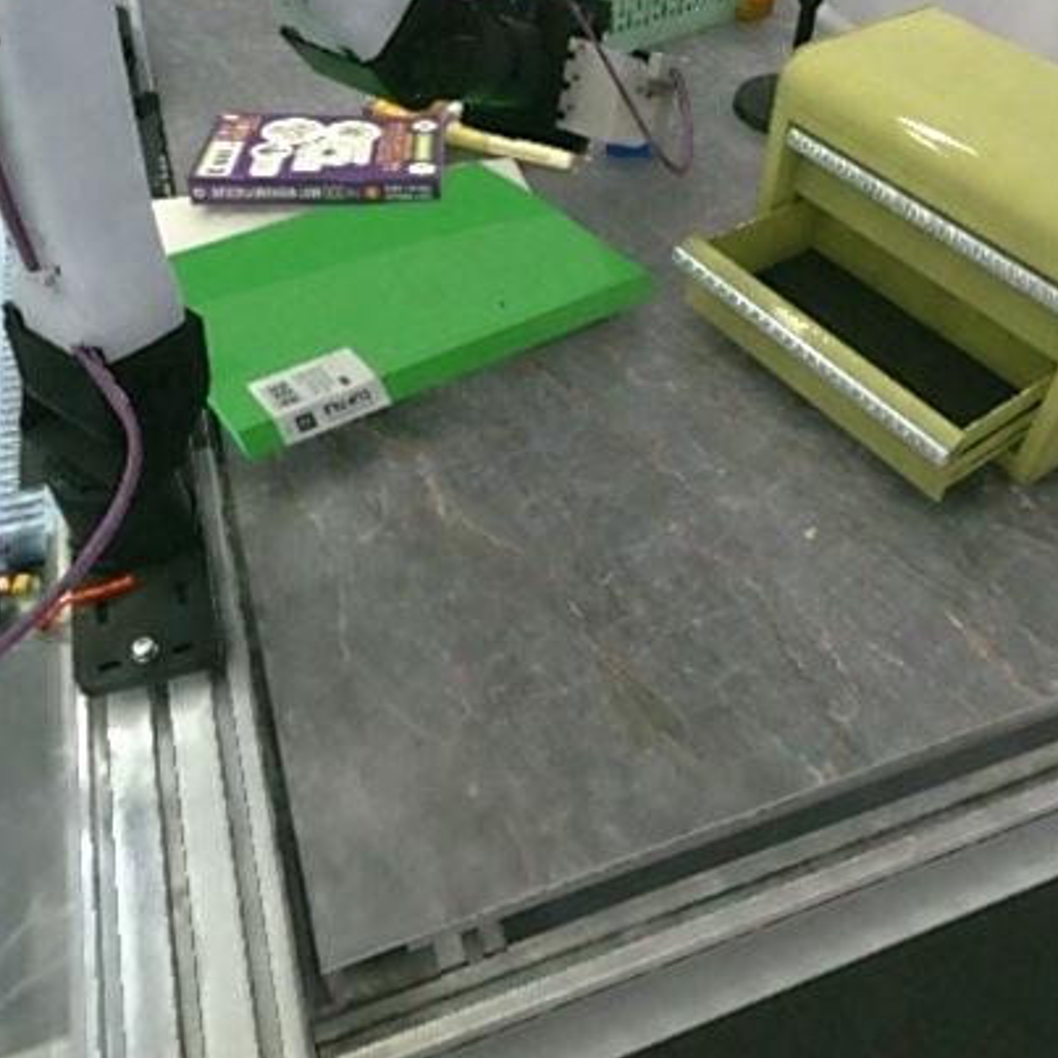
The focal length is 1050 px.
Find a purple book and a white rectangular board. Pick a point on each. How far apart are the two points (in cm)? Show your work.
Purple book: pixel (279, 177), depth ≈ 82.8 cm
White rectangular board: pixel (174, 234), depth ≈ 81.4 cm
Offset in the image plane ≈ 9.1 cm
Depth offset = 82.8 − 81.4 = 1.4 cm
Distance = √(offset in the image plane² + depth offset²) = √(9.1² + 1.4²) = 9.2 cm
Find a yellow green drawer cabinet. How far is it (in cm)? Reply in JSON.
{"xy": [980, 174], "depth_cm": 62.2}
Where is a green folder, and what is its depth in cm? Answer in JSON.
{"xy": [295, 311], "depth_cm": 72.2}
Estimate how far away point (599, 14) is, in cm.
71.4
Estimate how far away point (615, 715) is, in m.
0.551
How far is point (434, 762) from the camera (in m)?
0.526
